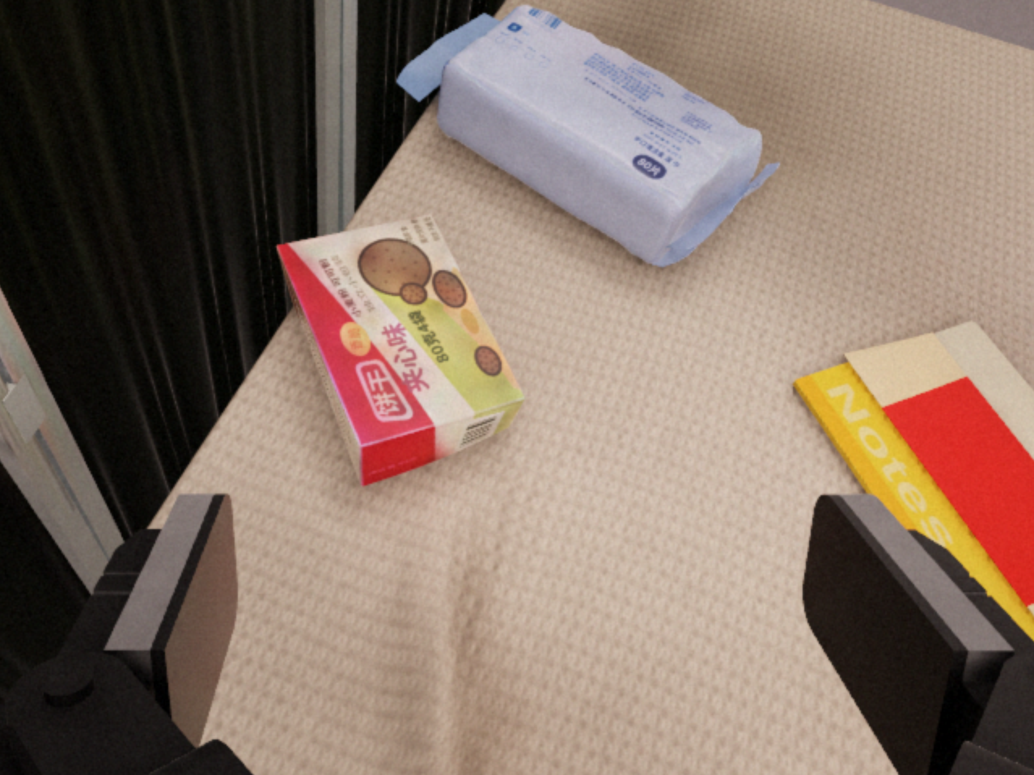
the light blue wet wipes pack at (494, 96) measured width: 12 cm
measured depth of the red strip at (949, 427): 60 cm
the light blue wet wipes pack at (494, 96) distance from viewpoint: 66 cm
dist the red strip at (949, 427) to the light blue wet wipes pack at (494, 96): 36 cm
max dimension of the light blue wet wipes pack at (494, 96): 25 cm
